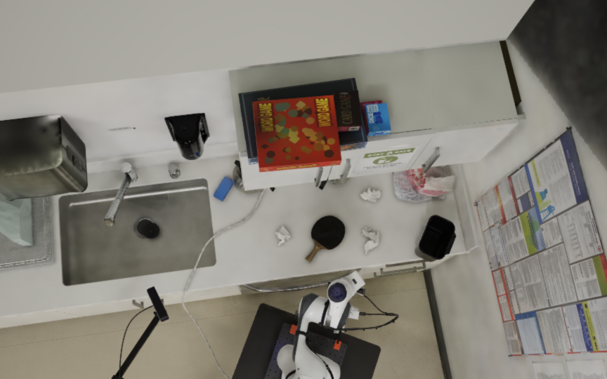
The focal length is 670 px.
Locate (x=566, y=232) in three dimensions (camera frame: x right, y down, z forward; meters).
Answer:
(0.859, 0.141, 2.191)

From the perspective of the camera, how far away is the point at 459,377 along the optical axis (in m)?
3.632

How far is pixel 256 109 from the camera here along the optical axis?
2.197 meters

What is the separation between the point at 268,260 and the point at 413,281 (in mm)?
1224

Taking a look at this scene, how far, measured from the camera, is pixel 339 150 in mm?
2177

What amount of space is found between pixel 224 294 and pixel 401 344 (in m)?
1.081

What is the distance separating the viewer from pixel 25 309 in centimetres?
302.0

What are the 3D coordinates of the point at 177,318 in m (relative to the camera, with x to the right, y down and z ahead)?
(-0.728, 0.748, 3.889)

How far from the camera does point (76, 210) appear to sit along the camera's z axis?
3292 millimetres

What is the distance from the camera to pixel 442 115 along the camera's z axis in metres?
2.362

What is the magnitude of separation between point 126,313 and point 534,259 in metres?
2.385

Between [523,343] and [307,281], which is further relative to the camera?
[307,281]

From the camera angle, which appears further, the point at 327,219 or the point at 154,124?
the point at 327,219

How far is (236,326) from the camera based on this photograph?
389.5cm

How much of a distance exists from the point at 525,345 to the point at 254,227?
4.249ft

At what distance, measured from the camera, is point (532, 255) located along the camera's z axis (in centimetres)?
248.3

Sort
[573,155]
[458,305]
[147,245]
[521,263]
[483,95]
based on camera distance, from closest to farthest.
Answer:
[573,155] < [483,95] < [521,263] < [147,245] < [458,305]
